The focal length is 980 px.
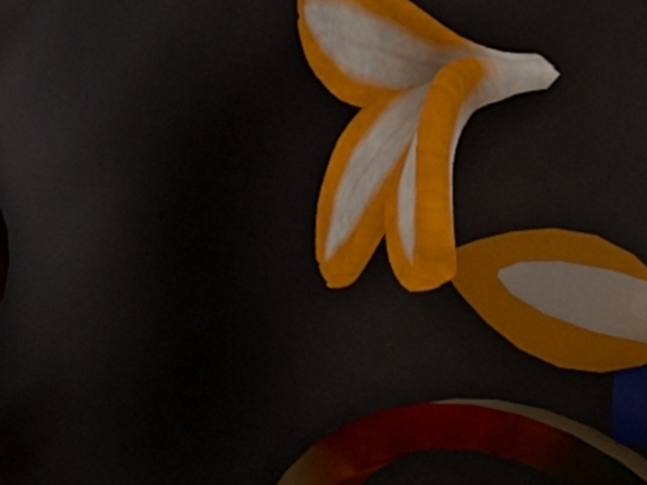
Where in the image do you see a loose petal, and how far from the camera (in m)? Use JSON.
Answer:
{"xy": [600, 315], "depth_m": 0.147}

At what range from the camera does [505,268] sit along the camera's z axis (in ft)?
0.51

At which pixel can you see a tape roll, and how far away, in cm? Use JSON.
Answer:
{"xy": [498, 424], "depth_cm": 14.8}

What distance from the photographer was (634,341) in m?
0.15

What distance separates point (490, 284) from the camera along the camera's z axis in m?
0.16

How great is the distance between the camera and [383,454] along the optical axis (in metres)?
0.16

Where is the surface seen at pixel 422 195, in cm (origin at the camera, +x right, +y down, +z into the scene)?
(1.3, -0.6, 13.1)

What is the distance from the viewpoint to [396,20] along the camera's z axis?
0.516 feet

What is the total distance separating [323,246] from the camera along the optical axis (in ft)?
0.57

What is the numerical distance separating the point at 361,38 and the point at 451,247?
4.8 cm

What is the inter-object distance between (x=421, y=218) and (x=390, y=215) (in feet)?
0.06

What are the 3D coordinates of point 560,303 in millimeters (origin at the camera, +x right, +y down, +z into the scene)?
(36, 9, 150)

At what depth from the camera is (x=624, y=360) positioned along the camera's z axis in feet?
0.48

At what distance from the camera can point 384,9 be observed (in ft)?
0.52

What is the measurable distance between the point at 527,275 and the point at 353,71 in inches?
1.81
